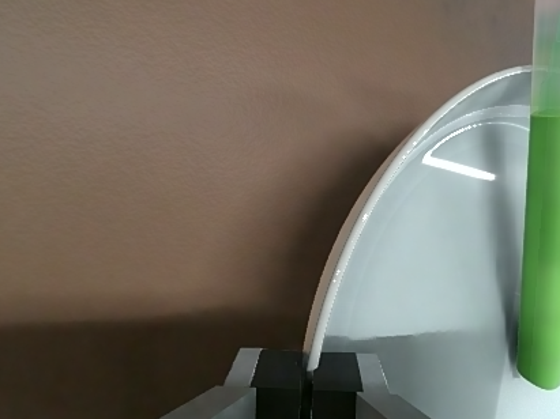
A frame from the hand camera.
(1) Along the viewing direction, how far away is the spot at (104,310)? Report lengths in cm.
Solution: Approximately 12.3 cm.
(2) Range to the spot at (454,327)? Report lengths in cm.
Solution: Approximately 11.9 cm.
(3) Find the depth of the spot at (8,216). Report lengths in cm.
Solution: Approximately 11.0 cm.
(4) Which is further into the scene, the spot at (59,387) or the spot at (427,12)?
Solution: The spot at (427,12).
